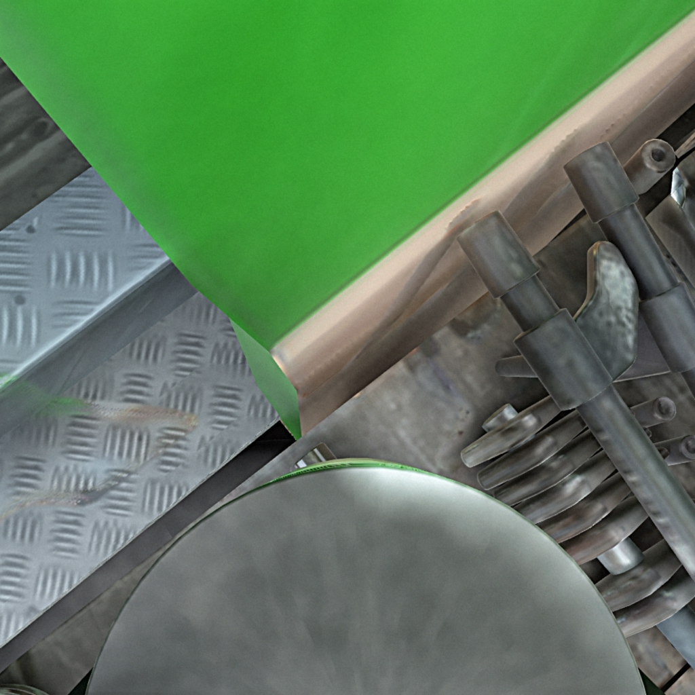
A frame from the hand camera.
Would the jaws have to travel up or down in the wrist-cam image to be aimed directly at the shift fork rod at 585,356?
A) down
B) up
B) up
how far sideways is the shift fork rod at 585,356 from the tool tip
A) right 3 inches
B) left 3 inches
A) right 3 inches
Tell me how far into the scene the shift fork rod at 585,356 sits, measured from the camera.
A) 15 inches
B) 9 inches
B) 9 inches
